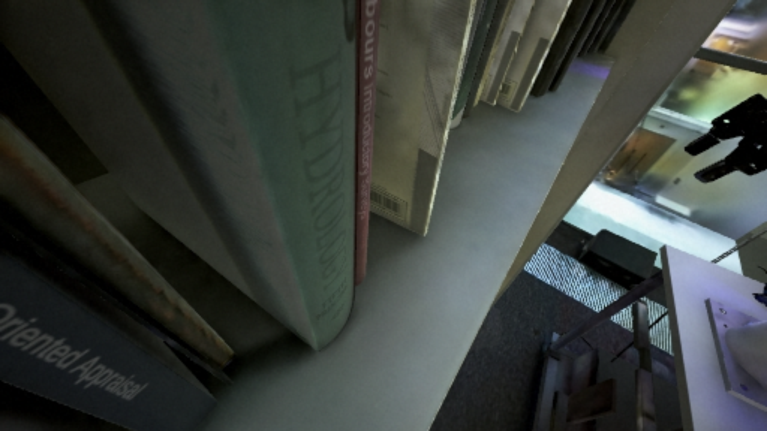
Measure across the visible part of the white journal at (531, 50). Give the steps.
Physical size ≈ 3.8 cm
Endpoints: (518, 45), (545, 57)
Size in pixels = √((545 − 518)² + (57 − 45)²) = 30 px
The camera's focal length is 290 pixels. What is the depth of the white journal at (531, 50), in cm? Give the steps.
Depth = focal length × physical size ÷ size in pixels = 290 × 3.8 ÷ 30 = 36.7 cm
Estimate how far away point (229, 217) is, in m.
0.10
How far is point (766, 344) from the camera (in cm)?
62.1
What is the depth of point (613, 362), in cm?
114.1
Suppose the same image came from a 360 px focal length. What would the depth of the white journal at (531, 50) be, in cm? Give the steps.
Depth = focal length × physical size ÷ size in pixels = 360 × 3.8 ÷ 30 = 45.6 cm
